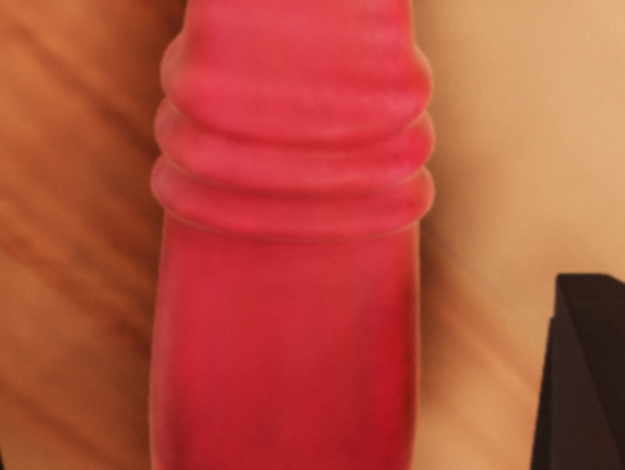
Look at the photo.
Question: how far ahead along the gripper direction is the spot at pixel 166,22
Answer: roughly 1.7 centimetres

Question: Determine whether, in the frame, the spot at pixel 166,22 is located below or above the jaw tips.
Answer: above

